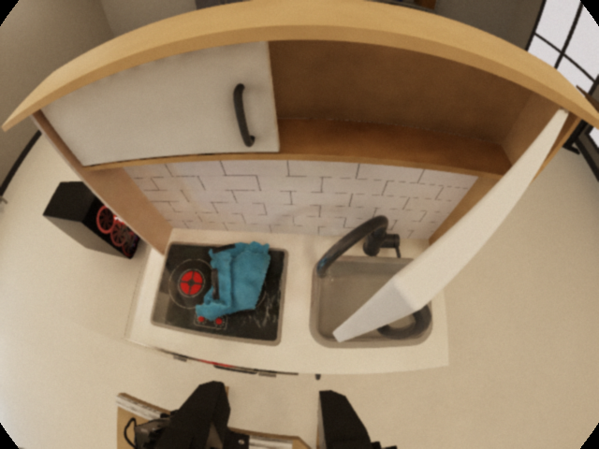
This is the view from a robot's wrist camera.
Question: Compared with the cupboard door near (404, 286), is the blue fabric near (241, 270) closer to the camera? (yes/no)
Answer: No

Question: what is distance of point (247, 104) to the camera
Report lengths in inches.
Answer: 7 in

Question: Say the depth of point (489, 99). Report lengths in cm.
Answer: 20 cm

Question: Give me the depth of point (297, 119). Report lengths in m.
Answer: 0.27 m

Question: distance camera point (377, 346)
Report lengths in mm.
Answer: 398 mm

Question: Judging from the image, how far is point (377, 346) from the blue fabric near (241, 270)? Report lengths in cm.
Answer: 29 cm

